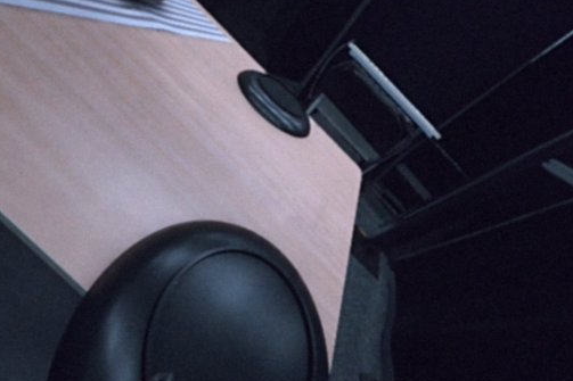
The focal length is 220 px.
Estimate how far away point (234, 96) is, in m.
0.416
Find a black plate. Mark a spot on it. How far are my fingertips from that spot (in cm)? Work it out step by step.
Where the fingertips would meet: pixel (277, 380), depth ≈ 10.4 cm
Black plate: pixel (253, 89), depth ≈ 44.2 cm
Ahead = object depth - fingertip depth = 44.2 - 10.4 = 33.8 cm
Right of the fingertips ≈ -2.8 cm
Down from the fingertips ≈ -29.7 cm
Total distance = √(ahead² + right² + down²) = √(33.8² + (-2.8)² + (-29.7)²) = 45.1 cm
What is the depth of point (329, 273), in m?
0.292
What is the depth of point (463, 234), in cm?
128.2
